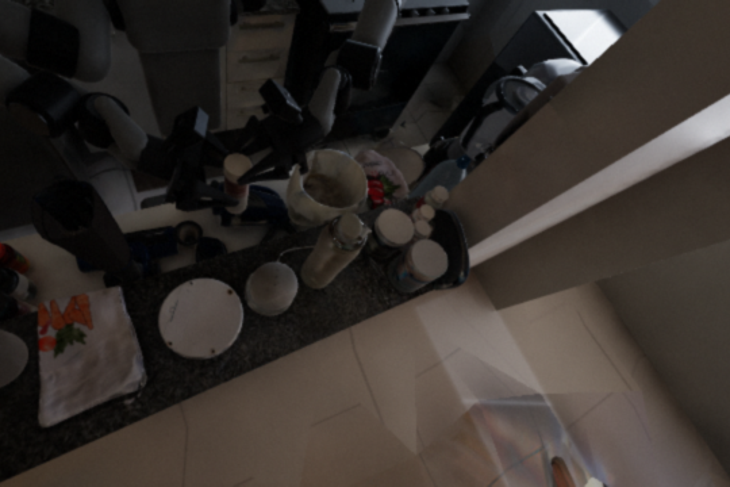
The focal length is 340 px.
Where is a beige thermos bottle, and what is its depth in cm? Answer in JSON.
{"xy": [323, 265], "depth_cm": 64.8}
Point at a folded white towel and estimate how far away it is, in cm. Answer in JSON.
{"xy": [100, 329], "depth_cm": 62.9}
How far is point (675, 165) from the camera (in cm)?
119.4
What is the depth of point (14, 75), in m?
0.403
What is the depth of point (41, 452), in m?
0.558
